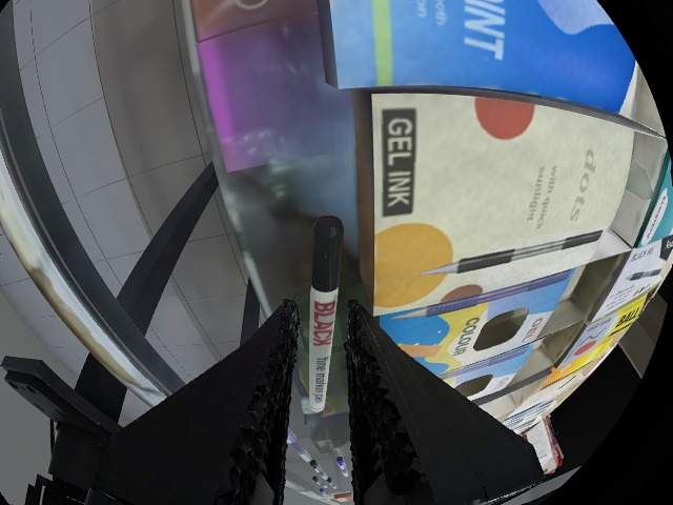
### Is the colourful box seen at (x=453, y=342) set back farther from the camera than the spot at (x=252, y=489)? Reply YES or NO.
YES

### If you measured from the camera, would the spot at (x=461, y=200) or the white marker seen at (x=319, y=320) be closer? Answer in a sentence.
The spot at (x=461, y=200) sits closer.

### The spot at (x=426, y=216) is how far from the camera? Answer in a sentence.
I'd say 71 mm.

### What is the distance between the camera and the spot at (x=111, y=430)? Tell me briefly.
Depth: 173 mm.

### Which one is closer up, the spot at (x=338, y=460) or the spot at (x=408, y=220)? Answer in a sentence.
The spot at (x=408, y=220) is nearer.

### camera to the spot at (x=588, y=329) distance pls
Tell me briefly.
About 142 mm.

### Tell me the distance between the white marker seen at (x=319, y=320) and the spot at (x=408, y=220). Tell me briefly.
55 mm

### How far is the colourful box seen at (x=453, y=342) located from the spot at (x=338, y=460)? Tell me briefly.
~258 mm

